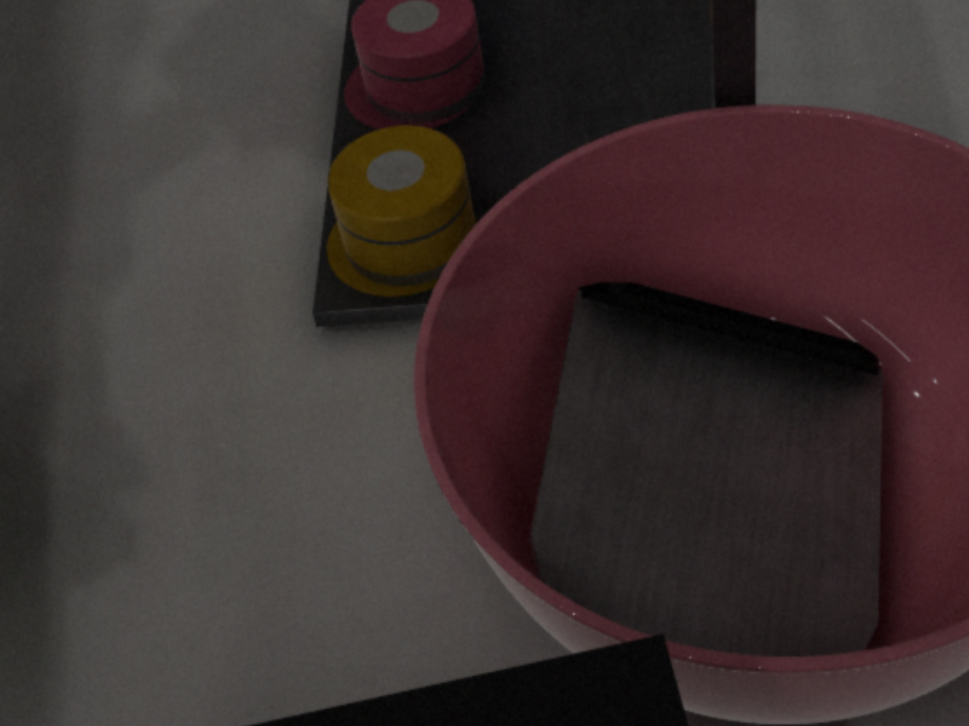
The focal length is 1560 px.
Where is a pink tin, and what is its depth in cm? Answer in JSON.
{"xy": [421, 40], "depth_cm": 46.5}
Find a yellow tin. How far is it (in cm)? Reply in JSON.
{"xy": [410, 195], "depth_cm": 41.9}
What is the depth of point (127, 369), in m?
0.432
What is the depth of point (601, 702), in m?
0.204
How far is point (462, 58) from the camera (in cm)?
47.1
